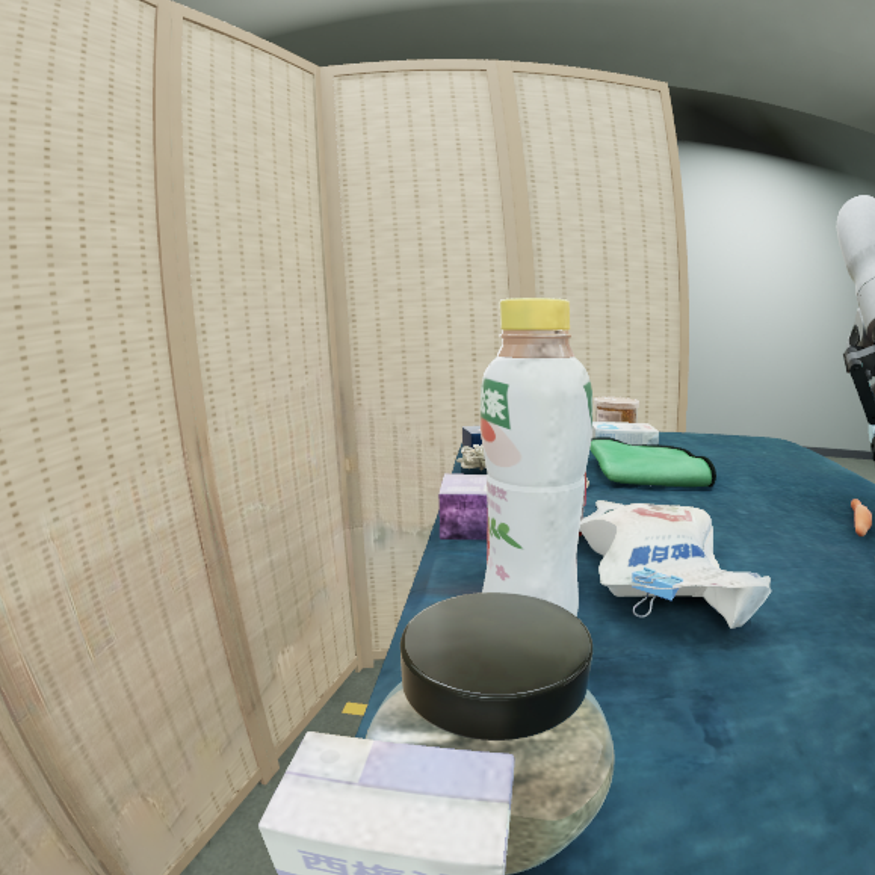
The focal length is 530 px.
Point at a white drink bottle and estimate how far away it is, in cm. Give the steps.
Position in the image: (547, 478)
Edges: (488, 473), (584, 473)
Size in pixels = 584 - 488 = 96 px
Physical size ≈ 5.5 cm
Distance = focal length * physical size / size in pixels = 530 * 5.5 / 96 = 30.4 cm
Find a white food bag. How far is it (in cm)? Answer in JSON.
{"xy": [621, 529], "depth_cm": 38.2}
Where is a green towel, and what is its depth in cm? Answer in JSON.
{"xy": [626, 470], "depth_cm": 62.2}
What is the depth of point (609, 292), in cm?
122.9
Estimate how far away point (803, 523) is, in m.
0.47
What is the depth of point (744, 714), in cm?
23.8
